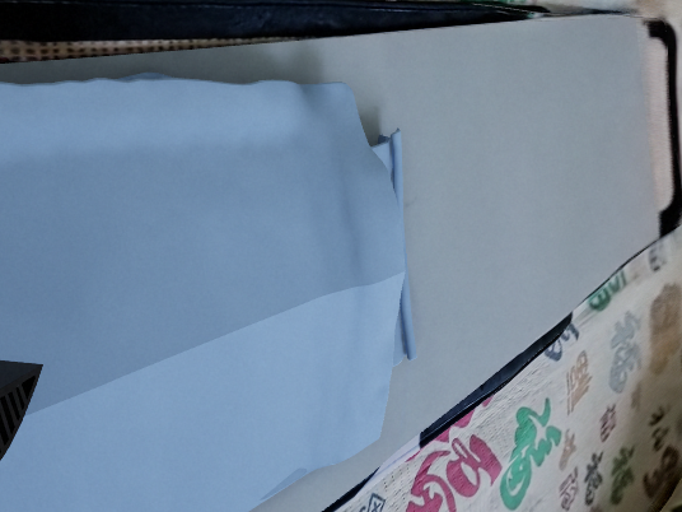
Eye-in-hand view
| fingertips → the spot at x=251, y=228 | 288 millimetres |
